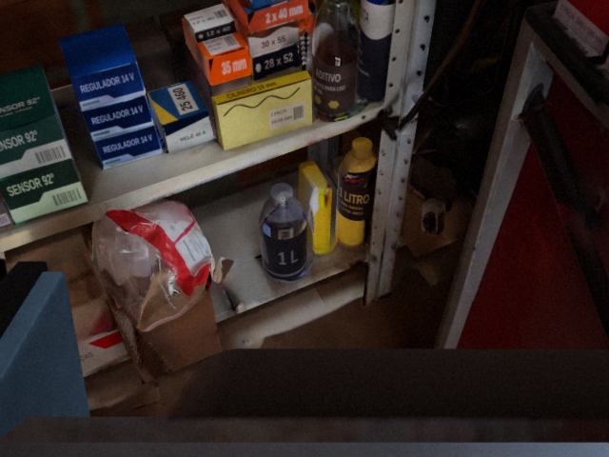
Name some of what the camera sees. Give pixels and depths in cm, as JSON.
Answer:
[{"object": "blue carton", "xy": [96, 64], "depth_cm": 92.6}, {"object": "orange carton", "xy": [225, 51], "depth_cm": 95.7}, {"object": "flat yellow container", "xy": [310, 185], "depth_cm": 128.8}, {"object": "green box", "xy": [43, 196], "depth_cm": 95.5}, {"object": "small carton", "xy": [207, 25], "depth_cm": 96.5}, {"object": "cylindrical container", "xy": [278, 235], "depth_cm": 127.3}]

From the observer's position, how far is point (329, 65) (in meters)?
1.022

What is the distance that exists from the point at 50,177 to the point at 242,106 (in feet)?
0.901

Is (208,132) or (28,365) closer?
(28,365)

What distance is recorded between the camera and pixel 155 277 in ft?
3.407

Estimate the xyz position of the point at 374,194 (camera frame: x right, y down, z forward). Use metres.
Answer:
(0.128, -0.062, 1.310)

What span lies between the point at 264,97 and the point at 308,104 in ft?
0.251

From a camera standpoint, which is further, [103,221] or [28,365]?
[103,221]

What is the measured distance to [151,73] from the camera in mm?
1086

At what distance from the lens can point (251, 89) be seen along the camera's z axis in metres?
1.006

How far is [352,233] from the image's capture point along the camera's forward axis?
1.386 metres

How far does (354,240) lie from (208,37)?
562 millimetres

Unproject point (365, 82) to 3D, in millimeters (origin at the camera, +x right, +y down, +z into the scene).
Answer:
(93, -222, 1092)

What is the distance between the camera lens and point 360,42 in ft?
3.448

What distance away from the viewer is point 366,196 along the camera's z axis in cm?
130.0

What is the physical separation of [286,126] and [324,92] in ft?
0.246

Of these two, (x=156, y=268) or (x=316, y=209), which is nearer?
(x=156, y=268)

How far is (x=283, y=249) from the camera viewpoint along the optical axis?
130.2 cm
